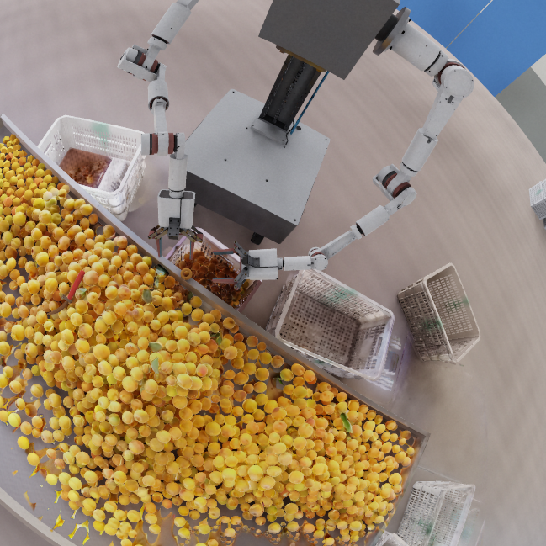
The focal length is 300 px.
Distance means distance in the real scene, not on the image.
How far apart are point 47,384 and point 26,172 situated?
0.748 meters

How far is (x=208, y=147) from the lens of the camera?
110.7 centimetres

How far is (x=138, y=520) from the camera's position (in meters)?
0.618

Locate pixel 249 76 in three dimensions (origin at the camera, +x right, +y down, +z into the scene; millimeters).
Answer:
(-191, -1459, 1875)

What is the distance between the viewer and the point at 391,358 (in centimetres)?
155.8

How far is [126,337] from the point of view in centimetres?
76.6

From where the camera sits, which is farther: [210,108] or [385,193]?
[210,108]

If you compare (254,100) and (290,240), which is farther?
(290,240)

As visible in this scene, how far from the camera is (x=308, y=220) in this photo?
5.383 feet

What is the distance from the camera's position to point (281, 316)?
1135 millimetres

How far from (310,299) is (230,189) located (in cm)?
70.3

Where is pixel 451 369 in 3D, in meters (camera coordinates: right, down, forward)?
(1.196, 0.667, 1.689)

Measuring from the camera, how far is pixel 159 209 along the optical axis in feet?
2.137

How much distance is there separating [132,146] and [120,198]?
321mm

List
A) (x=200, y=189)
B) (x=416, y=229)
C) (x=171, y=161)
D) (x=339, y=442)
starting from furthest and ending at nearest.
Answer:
(x=416, y=229) → (x=200, y=189) → (x=339, y=442) → (x=171, y=161)

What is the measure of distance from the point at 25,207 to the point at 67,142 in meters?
0.675

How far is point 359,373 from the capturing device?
117.0cm

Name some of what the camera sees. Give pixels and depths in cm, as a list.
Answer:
- plastic crate [421,310]: 153.0 cm
- empty crate [342,367]: 115.5 cm
- white crate [421,517]: 114.5 cm
